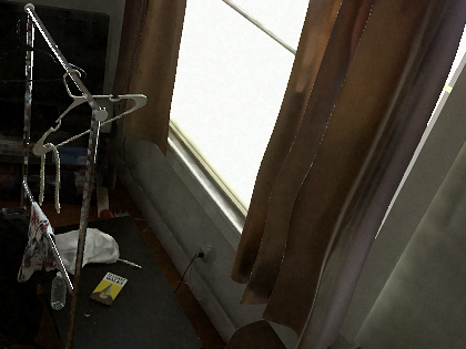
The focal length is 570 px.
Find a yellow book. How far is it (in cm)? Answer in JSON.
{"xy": [109, 286], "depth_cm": 261.7}
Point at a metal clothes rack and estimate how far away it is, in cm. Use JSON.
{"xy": [103, 114], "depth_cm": 154.5}
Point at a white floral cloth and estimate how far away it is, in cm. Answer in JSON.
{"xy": [39, 246], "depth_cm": 226.0}
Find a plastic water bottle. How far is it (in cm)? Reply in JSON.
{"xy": [58, 305], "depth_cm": 244.4}
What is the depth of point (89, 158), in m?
1.655
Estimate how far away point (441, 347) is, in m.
1.891
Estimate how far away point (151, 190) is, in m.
3.684
